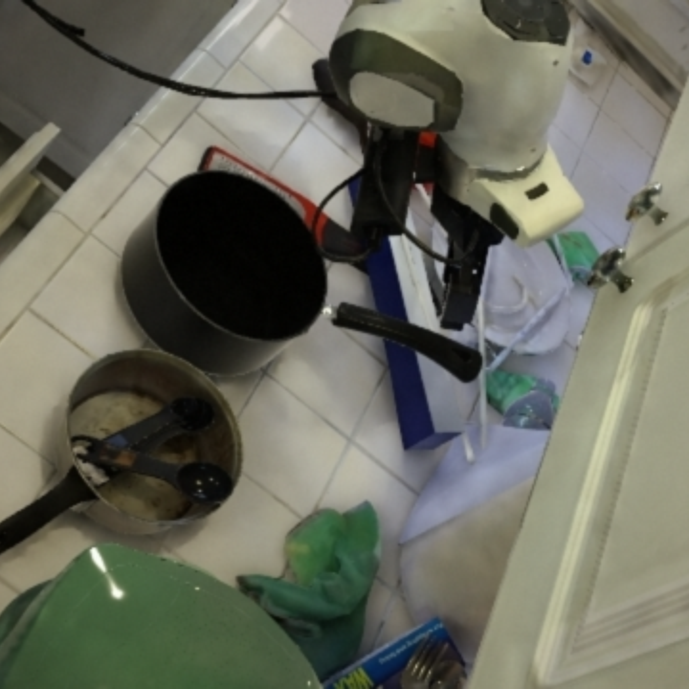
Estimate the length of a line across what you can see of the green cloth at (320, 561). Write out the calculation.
Physical span ≈ 10.4 cm
Edge pixels: (292, 528), (365, 615)
Span in the image = √((365 − 292)² + (615 − 528)²) = 114 px
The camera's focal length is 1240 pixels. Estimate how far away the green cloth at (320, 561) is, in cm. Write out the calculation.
Distance = focal length × physical span / span in the image = 1240 × 10.4 / 114 = 113.1 cm
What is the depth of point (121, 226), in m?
1.204
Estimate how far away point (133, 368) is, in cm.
109.6
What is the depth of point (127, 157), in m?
1.245
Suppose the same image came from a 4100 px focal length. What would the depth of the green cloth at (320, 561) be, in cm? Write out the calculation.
Distance = focal length × physical span / span in the image = 4100 × 10.4 / 114 = 374.0 cm
